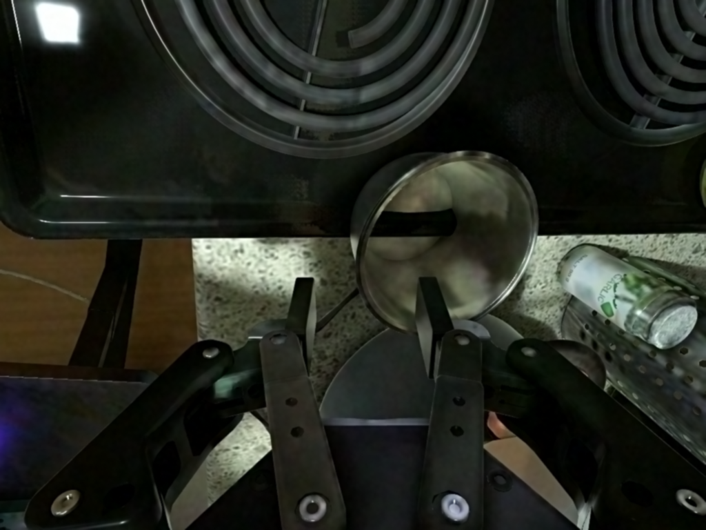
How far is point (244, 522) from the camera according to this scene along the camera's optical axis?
0.269ft

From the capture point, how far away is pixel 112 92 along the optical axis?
19.5cm

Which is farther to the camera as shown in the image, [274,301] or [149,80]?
[274,301]

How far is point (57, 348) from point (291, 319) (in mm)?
1345

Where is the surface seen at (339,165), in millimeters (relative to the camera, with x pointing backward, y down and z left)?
(-242, -56, 8)

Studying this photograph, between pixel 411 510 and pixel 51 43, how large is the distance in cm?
22.1

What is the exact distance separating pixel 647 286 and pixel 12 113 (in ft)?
1.330

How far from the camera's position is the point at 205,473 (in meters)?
0.987

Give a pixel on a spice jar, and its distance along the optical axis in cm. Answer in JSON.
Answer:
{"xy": [622, 297], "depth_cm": 33.3}

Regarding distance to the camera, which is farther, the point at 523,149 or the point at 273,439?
the point at 523,149

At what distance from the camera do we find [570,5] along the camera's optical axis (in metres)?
0.240

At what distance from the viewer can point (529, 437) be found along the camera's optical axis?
0.123 m

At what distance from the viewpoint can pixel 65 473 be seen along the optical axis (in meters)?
0.089

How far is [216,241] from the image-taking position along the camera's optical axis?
0.966ft

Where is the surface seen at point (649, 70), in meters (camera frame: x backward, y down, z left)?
(-0.255, -0.117, -0.177)

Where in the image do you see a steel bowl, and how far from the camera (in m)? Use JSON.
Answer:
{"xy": [388, 281], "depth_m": 0.267}

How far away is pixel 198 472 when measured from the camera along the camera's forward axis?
0.987 m

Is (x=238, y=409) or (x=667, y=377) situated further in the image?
(x=667, y=377)

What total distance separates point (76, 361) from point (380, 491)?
819mm
